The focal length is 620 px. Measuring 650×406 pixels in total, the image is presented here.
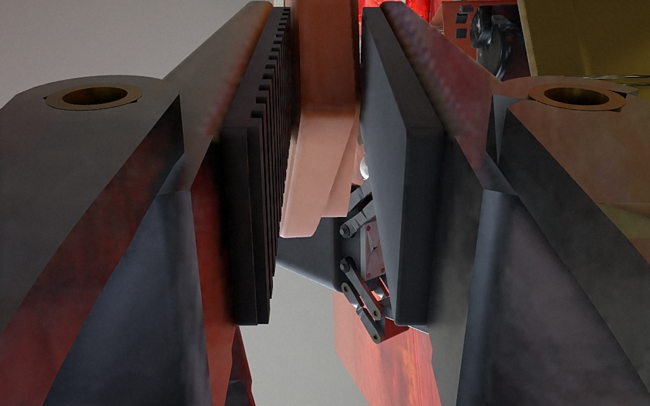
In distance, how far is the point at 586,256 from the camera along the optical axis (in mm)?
27

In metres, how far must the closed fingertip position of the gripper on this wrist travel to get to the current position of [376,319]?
0.369

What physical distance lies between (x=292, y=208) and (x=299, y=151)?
3.0cm

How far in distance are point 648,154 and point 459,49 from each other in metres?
0.045

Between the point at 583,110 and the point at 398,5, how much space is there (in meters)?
0.070

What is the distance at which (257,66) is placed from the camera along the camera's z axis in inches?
2.73

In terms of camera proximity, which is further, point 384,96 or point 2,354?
point 384,96

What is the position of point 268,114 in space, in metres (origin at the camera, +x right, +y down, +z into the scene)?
(-0.006, -0.009, 0.061)

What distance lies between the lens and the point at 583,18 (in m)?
0.201

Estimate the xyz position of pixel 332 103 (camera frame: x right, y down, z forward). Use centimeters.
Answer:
(0.1, -1.5, 9.2)

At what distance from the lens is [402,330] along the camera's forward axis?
0.475 meters

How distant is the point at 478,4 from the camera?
1.295 ft

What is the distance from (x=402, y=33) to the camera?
82 millimetres

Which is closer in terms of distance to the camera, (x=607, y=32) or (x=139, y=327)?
(x=139, y=327)

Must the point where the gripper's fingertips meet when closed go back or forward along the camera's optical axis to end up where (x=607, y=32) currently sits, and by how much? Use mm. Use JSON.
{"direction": "forward", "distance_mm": 91}

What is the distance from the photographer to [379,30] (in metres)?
0.088

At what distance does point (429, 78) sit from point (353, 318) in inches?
66.58

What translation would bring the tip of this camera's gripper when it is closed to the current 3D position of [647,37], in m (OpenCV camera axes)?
(0.103, -0.029, 0.091)

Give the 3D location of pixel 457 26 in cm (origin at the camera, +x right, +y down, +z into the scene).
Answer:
(8.4, -11.1, 39.2)

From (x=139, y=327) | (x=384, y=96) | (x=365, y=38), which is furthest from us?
(x=365, y=38)

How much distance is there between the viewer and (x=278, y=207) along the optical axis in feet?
0.248

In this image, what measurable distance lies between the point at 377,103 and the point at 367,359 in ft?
4.640

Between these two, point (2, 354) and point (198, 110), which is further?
point (198, 110)

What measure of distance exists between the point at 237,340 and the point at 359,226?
6.59 inches

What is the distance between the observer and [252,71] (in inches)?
2.65

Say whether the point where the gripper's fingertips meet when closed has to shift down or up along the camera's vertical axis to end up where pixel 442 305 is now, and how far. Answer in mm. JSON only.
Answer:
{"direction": "down", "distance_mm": 32}

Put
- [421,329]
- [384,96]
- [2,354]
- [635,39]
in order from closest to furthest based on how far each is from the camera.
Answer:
1. [2,354]
2. [384,96]
3. [635,39]
4. [421,329]
